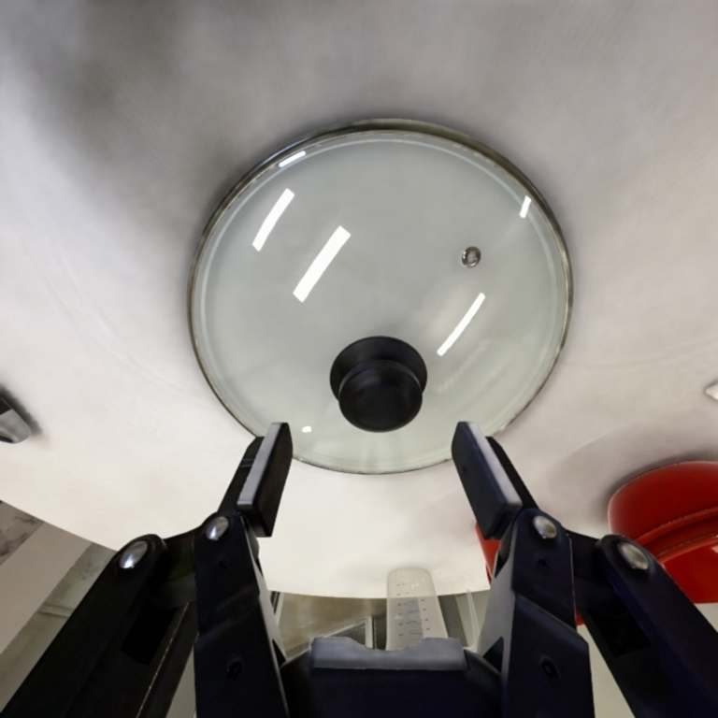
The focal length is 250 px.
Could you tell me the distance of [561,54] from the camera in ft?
0.35

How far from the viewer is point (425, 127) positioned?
0.11 meters

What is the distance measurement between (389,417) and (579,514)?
1.050ft

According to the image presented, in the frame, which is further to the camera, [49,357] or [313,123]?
[49,357]

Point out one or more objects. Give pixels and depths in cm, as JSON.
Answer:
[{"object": "glass lid", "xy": [315, 256], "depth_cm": 12.6}]

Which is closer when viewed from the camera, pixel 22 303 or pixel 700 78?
pixel 700 78

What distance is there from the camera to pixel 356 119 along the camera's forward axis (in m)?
0.12

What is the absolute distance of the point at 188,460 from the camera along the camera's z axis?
9.65 inches

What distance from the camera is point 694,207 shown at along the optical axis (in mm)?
135

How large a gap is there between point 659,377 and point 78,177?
395mm

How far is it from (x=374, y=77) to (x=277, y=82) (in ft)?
0.14

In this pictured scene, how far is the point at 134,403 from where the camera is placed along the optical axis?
0.21m

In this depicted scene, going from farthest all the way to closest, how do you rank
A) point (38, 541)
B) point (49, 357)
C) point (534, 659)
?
point (38, 541)
point (49, 357)
point (534, 659)

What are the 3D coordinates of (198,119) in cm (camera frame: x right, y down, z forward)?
(-7.6, -11.3, 11.8)

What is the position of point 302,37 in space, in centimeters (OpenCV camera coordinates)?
(-2.4, -13.5, 10.5)

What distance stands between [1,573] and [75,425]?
1199 mm

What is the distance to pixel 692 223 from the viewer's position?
0.456ft

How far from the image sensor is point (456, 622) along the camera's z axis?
582mm
